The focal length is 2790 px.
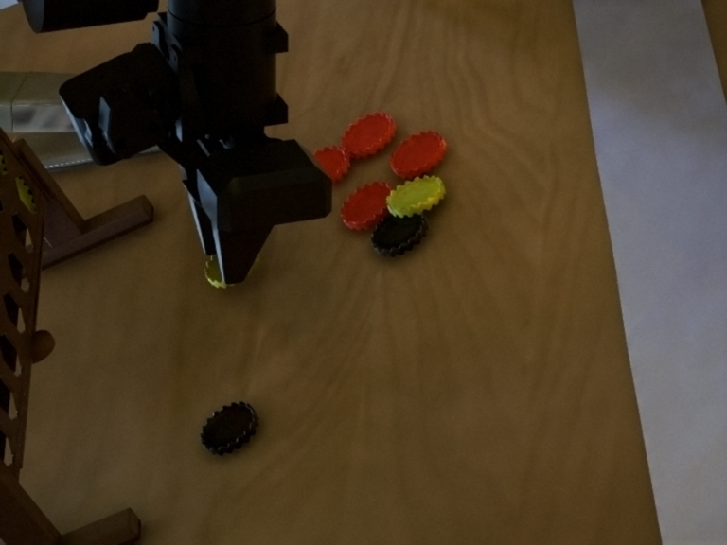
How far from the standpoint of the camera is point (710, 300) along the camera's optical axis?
4.371 ft

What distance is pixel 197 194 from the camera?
145.4 centimetres

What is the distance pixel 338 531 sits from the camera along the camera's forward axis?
4.411 feet

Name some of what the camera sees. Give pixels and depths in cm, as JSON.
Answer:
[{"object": "red disc", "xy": [367, 201], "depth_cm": 152.1}, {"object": "black disc", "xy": [225, 435], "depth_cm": 143.2}]

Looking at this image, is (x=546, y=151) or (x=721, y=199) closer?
(x=721, y=199)

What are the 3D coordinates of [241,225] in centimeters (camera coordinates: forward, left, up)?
(140.9, 6.1, 2.4)

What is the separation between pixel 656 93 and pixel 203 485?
1.036 ft

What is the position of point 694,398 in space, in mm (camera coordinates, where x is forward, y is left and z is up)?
(1289, -153, -58)

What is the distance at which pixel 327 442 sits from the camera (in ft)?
4.58

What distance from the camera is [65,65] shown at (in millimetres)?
1799

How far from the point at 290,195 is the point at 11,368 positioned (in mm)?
193

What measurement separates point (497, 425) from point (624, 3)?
0.31 m

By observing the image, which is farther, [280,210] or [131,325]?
[131,325]

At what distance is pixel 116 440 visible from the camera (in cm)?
148.3

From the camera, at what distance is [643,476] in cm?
127.1

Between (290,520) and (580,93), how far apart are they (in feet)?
0.99

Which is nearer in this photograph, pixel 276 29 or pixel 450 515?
pixel 450 515

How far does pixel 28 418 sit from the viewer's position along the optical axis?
1536 millimetres
